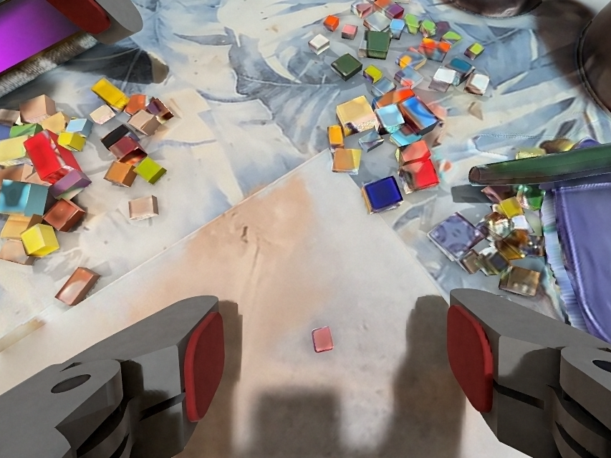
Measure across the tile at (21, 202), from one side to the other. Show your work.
Physical size ≈ 2.3 cm
Edges: (20, 216), (24, 181)
Size in pixels = √((24 − 20)² + (216 − 181)²) = 35 px
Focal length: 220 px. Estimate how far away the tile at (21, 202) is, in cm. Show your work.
Depth = focal length × physical size / size in pixels = 220 × 2.3 / 35 = 14.5 cm
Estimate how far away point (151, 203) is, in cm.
15.2
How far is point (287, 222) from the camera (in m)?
0.151
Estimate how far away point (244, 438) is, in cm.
12.2
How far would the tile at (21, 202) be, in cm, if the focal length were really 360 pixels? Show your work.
Depth = focal length × physical size / size in pixels = 360 × 2.3 / 35 = 23.7 cm
